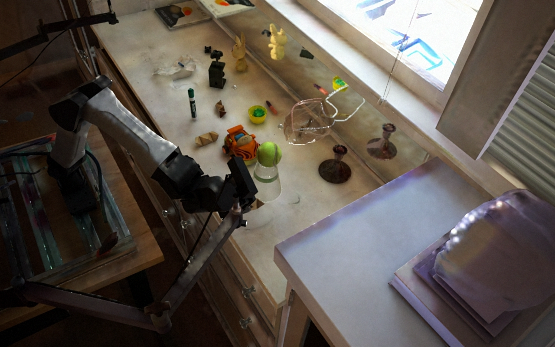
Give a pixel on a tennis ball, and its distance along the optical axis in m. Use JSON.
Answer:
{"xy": [266, 158], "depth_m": 1.021}

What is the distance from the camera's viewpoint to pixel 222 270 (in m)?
1.37

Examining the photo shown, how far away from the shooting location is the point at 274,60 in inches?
57.20

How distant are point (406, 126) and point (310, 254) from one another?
1.422 feet

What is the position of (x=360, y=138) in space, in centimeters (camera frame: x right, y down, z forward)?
(23.9, -10.2, 120.5)

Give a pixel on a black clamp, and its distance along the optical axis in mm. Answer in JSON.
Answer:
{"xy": [219, 73], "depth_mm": 1388}

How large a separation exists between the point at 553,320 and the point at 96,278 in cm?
98.0

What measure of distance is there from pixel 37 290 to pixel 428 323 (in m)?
0.63

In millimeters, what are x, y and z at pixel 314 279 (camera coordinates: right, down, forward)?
(66, 190, 750)

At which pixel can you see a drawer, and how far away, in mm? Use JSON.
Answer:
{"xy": [265, 336], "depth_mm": 1207}

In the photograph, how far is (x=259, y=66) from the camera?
1.54 m

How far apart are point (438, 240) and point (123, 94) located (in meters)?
1.24

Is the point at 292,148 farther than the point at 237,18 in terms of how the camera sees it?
No

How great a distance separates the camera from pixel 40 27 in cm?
139.2

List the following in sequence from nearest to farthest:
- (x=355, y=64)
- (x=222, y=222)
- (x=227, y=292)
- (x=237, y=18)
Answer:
(x=222, y=222)
(x=355, y=64)
(x=227, y=292)
(x=237, y=18)

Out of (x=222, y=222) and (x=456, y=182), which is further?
(x=456, y=182)

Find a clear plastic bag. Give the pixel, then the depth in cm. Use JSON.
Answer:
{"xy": [303, 108], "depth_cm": 129.2}

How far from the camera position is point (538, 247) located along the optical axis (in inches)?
22.41

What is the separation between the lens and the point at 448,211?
867 millimetres

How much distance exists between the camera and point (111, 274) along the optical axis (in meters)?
1.05

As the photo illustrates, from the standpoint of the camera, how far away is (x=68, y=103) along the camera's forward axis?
31.05 inches
